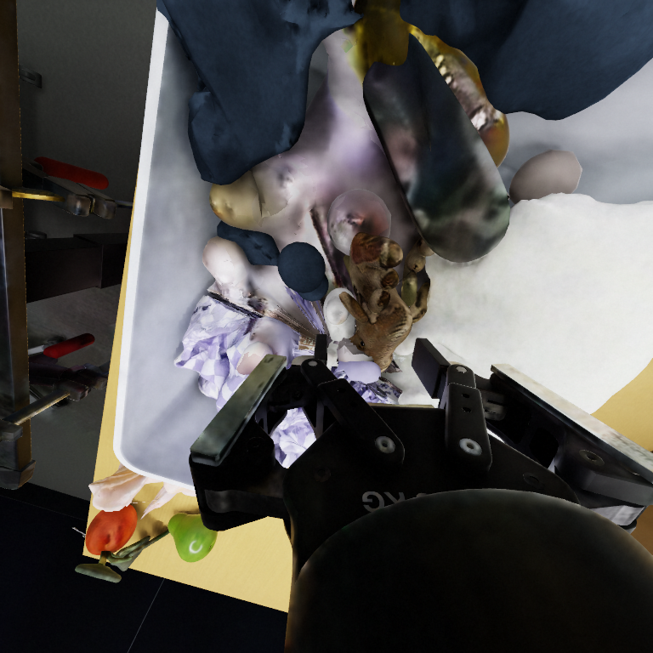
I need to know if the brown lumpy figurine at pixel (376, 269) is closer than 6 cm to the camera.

No

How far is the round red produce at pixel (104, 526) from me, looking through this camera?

43 cm

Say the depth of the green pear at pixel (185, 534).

44 cm

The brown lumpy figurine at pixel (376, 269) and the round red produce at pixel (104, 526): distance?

62 cm

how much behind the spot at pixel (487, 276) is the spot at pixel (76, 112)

70 cm

